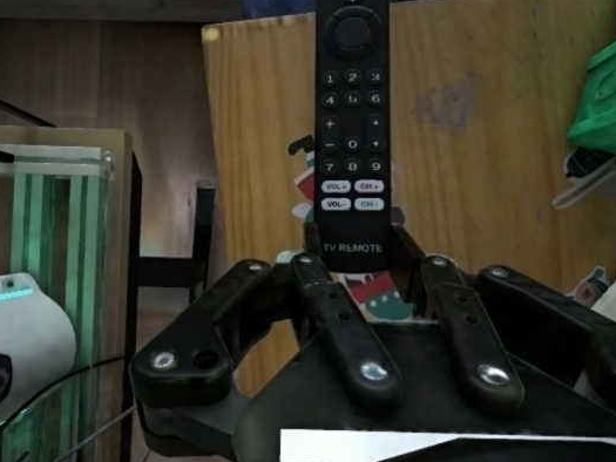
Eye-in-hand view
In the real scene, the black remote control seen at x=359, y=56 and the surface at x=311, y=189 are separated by 113mm, point to point.
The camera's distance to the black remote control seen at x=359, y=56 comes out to 170mm.
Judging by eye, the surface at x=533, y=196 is 278mm from the camera.
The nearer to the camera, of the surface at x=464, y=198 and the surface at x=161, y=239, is the surface at x=464, y=198.
